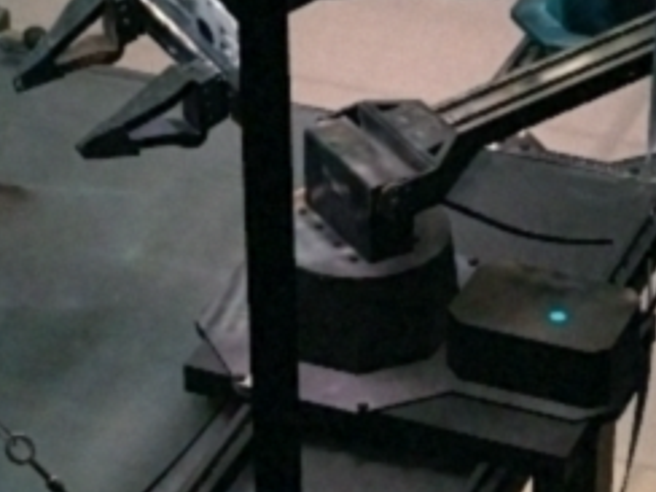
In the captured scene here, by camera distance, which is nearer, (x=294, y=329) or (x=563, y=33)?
(x=294, y=329)

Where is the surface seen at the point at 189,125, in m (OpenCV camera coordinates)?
(-0.084, -0.074, 2.054)

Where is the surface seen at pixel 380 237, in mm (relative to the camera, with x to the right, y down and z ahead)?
(34, -5, 2186)

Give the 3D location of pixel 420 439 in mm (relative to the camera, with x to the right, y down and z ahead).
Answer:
(60, 126, 2182)

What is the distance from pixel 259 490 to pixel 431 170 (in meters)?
0.43

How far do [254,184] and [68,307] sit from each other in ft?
2.20

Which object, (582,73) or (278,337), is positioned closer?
(278,337)

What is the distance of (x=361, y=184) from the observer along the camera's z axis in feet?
7.12

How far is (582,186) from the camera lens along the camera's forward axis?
2.50 metres

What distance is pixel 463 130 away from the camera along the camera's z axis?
221.2 centimetres

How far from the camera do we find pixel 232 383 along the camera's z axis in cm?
222.1

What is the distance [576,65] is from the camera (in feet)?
7.41

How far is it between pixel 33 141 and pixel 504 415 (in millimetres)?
536

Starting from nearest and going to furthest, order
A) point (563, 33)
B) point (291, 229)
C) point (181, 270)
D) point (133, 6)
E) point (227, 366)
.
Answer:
point (291, 229)
point (133, 6)
point (227, 366)
point (181, 270)
point (563, 33)

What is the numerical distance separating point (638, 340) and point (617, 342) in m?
0.05

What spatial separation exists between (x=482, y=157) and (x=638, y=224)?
16.7 centimetres

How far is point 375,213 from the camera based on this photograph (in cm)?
217.4

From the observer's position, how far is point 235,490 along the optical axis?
7.136 feet

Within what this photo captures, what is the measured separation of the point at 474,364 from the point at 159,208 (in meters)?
0.36

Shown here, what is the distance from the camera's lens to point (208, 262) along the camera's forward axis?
240.7 cm

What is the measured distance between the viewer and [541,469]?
2.15 metres

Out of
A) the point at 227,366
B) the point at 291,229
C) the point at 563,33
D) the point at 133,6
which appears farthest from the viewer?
the point at 563,33

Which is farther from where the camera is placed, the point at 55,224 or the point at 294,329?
the point at 55,224
